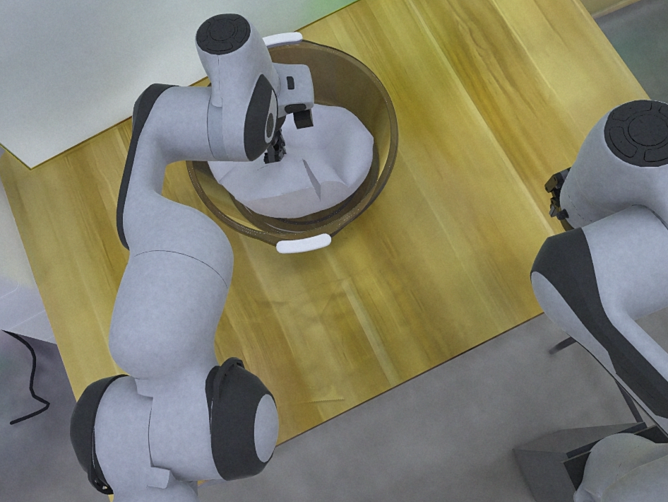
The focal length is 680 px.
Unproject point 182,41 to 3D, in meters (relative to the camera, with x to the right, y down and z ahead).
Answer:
(-0.289, -0.399, 1.296)

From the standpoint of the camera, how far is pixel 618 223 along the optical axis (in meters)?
0.599

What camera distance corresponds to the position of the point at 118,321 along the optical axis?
2.140 ft

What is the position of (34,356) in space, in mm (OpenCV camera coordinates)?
(-908, 320, 2049)

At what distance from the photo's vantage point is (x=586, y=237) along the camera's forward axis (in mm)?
600

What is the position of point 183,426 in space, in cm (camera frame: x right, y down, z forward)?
(-14.5, 16.9, 65.1)

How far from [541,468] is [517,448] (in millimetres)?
284

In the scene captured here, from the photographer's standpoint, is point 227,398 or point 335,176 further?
point 335,176

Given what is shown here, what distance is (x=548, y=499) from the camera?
1521 millimetres

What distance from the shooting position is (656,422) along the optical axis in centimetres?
55.0

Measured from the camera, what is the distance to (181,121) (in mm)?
848

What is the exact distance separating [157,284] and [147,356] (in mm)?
70

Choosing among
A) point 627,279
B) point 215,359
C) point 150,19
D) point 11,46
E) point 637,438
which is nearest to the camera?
point 627,279

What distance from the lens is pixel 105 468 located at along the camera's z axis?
0.673 m

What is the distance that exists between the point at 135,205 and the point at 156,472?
287mm

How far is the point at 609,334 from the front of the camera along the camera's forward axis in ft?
1.827

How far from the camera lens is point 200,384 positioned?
2.167 feet

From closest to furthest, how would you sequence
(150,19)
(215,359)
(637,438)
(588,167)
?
(588,167) < (215,359) < (637,438) < (150,19)

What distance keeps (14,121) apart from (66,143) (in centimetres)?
12.0

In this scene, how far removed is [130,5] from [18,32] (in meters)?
0.190

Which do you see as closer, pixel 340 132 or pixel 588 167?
pixel 588 167

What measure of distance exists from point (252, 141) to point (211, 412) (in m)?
0.357

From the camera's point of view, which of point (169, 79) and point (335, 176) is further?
point (169, 79)
